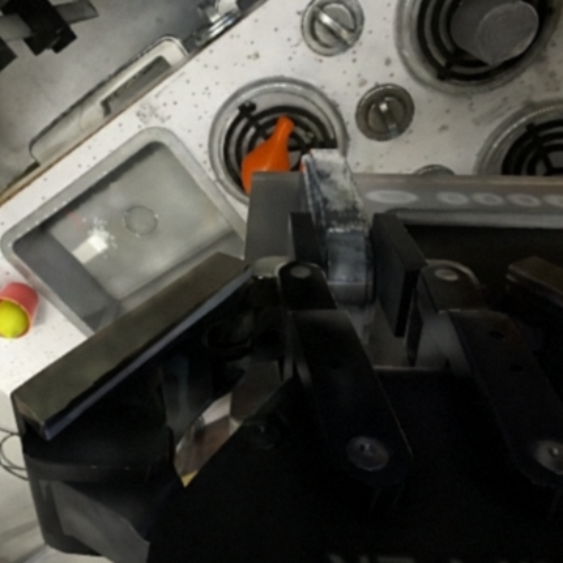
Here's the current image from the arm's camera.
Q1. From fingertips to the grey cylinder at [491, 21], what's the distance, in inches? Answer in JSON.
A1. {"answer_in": 12.1}

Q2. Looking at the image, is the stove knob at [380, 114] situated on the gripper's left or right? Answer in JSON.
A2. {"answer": "right"}

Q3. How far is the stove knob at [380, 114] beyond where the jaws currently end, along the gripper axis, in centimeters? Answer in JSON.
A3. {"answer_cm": 33.9}

